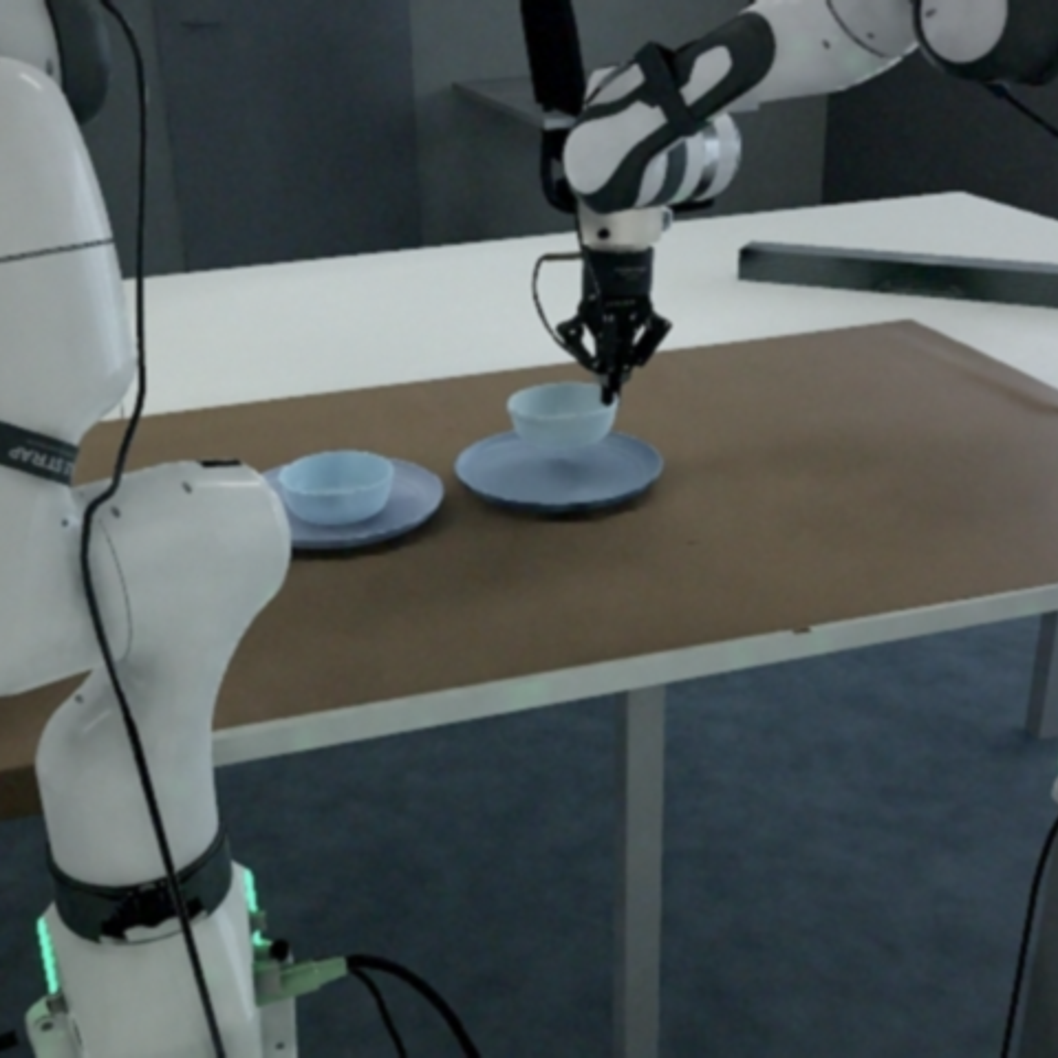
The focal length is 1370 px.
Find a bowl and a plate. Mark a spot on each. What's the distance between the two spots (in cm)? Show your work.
Bowl: pixel (556, 411), depth: about 155.6 cm
Plate: pixel (510, 468), depth: about 153.8 cm
Offset across the image: about 8.5 cm
Depth offset = 155.6 - 153.8 = 1.8 cm
Total distance = sqrt(offset across the image^2 + depth offset^2) = sqrt(8.5^2 + 1.8^2) = 8.7 cm
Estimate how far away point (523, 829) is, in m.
2.168
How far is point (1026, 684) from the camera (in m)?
2.484
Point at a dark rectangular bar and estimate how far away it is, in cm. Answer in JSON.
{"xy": [878, 276], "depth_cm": 213.4}
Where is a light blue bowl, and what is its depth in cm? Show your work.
Pixel: (338, 501)
Edge pixels: (282, 488), (390, 488)
Size in pixels = 390 - 282 = 108 px
Actual size: about 11.1 cm
Depth = focal length * actual size / size in pixels = 1370 * 11.1 / 108 = 140.8 cm
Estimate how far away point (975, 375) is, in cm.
175.6
